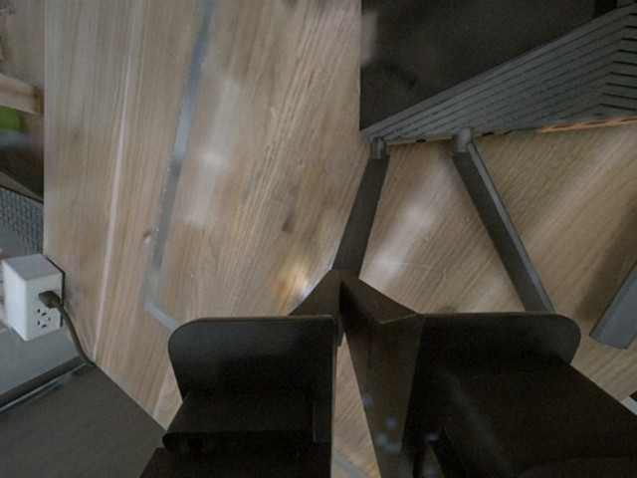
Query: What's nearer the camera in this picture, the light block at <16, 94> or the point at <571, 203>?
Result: The point at <571, 203>.
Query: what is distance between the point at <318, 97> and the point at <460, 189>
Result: 0.145 meters.
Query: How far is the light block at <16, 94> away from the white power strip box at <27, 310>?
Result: 0.366 meters.
